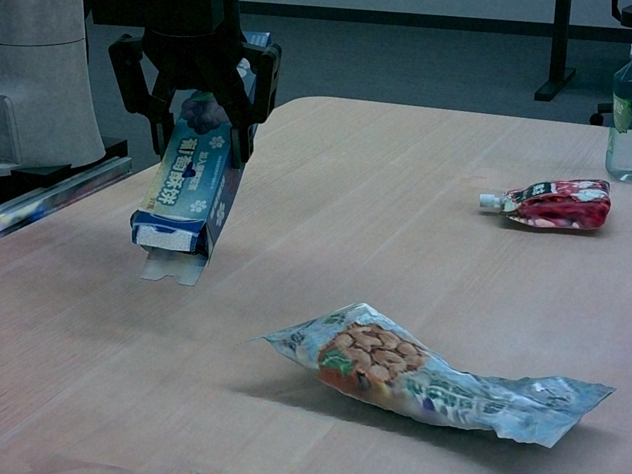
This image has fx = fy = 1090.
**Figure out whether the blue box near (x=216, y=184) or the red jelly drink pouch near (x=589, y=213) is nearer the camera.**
The blue box

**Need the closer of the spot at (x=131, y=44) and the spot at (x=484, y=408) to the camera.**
The spot at (x=484, y=408)

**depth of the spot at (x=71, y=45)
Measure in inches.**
48.5 inches

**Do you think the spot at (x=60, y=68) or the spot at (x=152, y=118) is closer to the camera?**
The spot at (x=152, y=118)

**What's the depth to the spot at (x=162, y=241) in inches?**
32.4 inches

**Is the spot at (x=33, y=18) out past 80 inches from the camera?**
No

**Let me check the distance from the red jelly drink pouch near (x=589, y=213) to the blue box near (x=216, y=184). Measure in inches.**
16.5 inches

